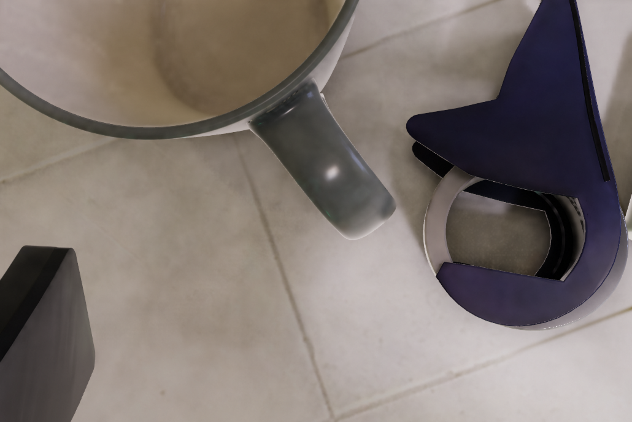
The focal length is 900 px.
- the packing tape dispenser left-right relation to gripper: right
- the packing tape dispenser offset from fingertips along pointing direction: 3.5 inches
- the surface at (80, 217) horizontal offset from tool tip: 3.9 inches to the left
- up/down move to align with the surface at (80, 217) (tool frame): 2.5 inches down
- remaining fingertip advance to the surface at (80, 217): 5.2 inches
